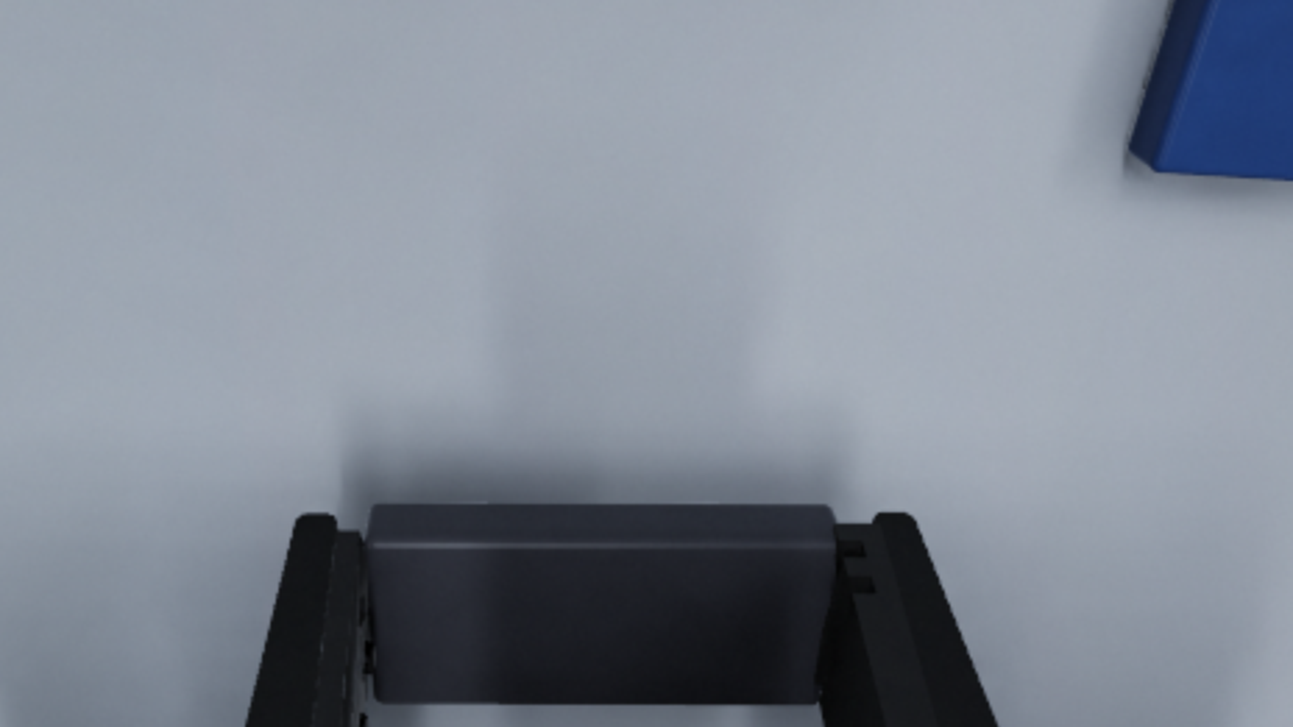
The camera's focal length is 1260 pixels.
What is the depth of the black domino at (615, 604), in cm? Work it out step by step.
Actual size ≈ 4.2 cm
Edge pixels: (367, 604), (829, 604)
Apparent size = 829 - 367 = 462 px
Depth = focal length · actual size / apparent size = 1260 · 4.2 / 462 = 11.5 cm
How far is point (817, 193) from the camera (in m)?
0.128
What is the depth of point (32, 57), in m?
0.121
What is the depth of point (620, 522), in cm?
11.4
